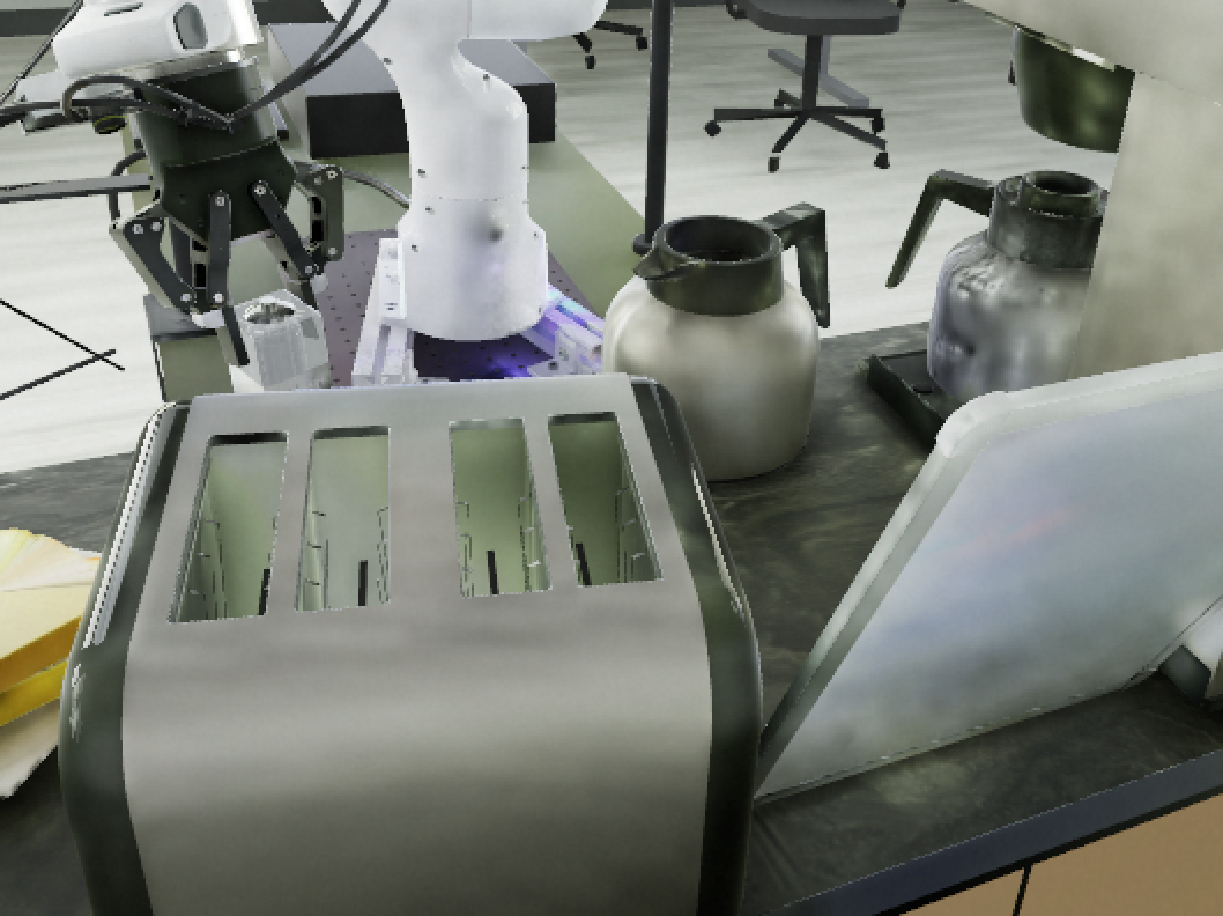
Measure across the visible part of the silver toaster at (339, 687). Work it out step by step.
True size ≈ 26.7 cm
Edge pixels: (57, 731), (753, 623)
Size in pixels = √((753 - 57)² + (731 - 623)²) = 704 px
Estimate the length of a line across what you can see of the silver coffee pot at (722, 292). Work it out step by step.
True size ≈ 20.3 cm
Edge pixels: (715, 215), (715, 482)
Size in pixels = 482 - 215 = 267 px
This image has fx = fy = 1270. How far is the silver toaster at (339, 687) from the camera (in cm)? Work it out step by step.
Depth = focal length × true size / size in pixels = 1270 × 26.7 / 704 = 48.2 cm
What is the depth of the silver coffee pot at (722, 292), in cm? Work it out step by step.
Depth = focal length × true size / size in pixels = 1270 × 20.3 / 267 = 96.6 cm
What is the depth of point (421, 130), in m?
1.154
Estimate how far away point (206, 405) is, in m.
0.634
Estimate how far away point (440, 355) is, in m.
1.290
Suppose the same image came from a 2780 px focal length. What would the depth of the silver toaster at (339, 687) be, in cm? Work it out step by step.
Depth = focal length × true size / size in pixels = 2780 × 26.7 / 704 = 105.4 cm
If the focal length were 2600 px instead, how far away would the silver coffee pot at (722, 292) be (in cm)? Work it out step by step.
Depth = focal length × true size / size in pixels = 2600 × 20.3 / 267 = 197.7 cm
